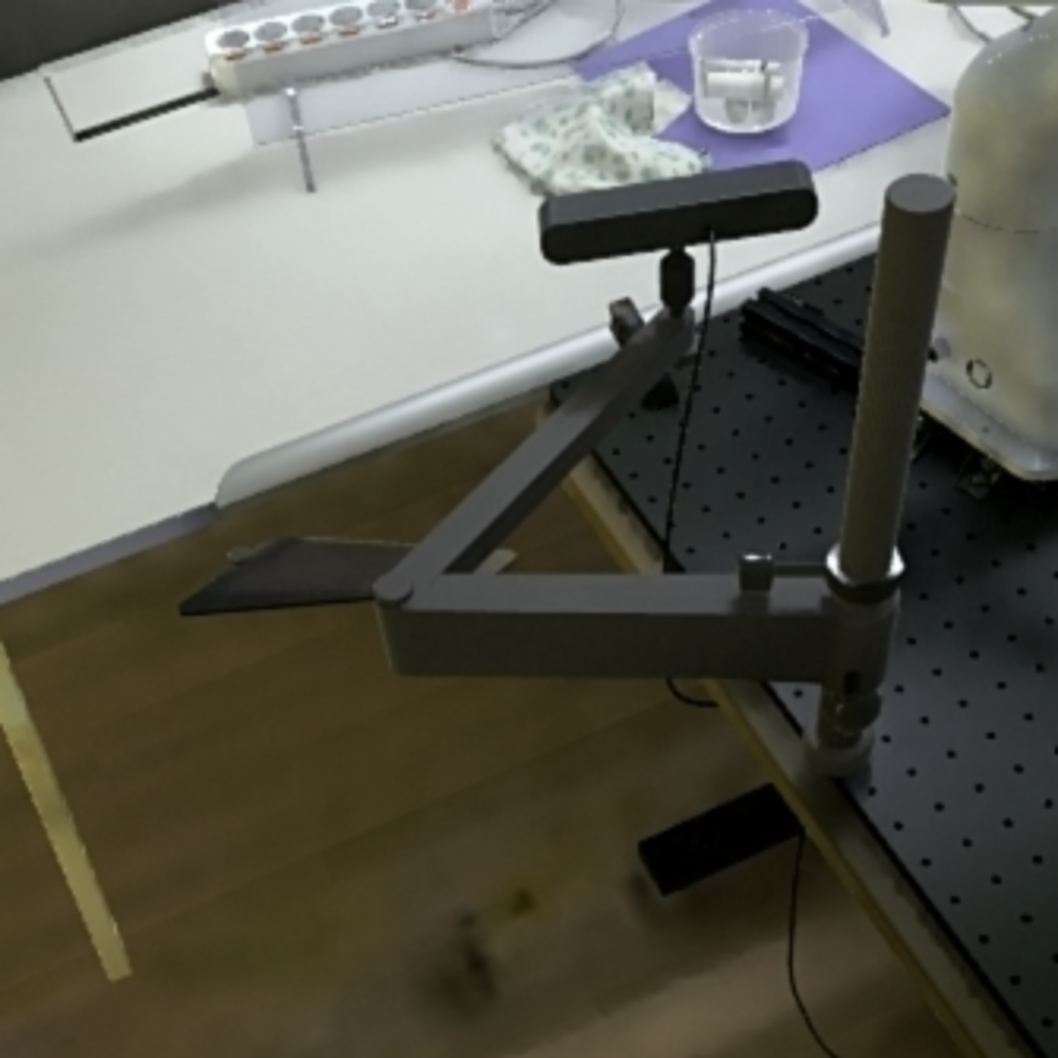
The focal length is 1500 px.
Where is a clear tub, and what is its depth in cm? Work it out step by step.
Pixel: (718, 90)
Opposite edges: (694, 71), (801, 71)
Size in the image = 801 - 694 = 107 px
True size ≈ 10.2 cm
Depth = focal length * true size / size in the image = 1500 * 10.2 / 107 = 143.0 cm
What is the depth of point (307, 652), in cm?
208.7
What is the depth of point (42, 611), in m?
2.187
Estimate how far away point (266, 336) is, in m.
1.384
